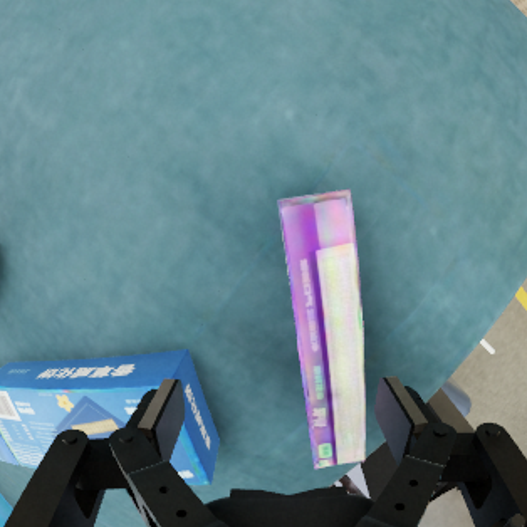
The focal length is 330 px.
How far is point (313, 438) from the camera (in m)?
0.192
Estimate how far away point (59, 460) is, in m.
0.069
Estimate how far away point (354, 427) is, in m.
0.190
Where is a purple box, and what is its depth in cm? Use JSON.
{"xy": [331, 289], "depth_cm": 17.7}
